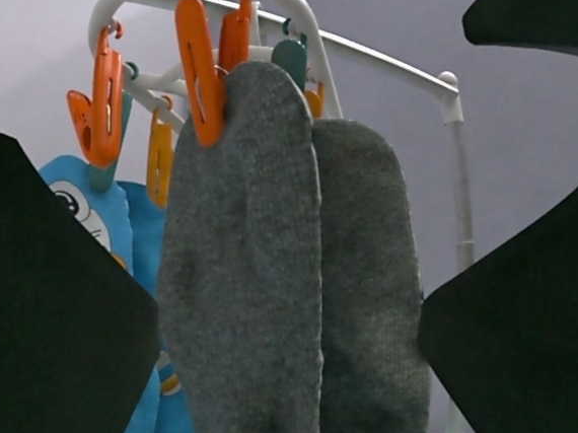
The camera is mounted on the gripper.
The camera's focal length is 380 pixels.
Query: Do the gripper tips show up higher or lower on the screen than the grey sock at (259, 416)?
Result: higher
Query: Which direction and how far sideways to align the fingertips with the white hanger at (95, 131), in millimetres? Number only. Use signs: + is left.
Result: +79
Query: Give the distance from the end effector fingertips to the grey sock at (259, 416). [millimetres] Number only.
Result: 65
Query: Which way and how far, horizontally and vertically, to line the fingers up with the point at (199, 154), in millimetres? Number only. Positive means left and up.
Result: [+32, +23]
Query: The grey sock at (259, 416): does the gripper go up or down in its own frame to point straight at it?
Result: down
